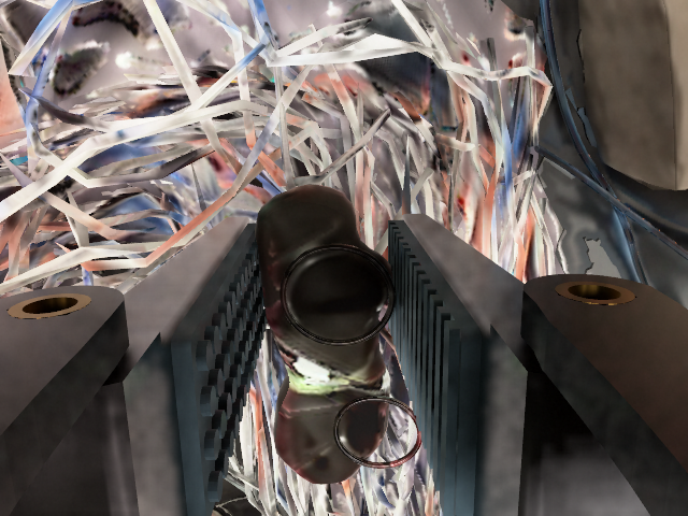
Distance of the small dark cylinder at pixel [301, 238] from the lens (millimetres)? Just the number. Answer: 99
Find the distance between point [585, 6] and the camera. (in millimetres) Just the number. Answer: 164
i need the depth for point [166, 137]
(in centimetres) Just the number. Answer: 14.1
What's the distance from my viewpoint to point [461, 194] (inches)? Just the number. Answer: 6.4
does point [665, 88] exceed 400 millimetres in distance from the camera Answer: no
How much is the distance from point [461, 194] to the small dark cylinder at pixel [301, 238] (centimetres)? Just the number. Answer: 7.7
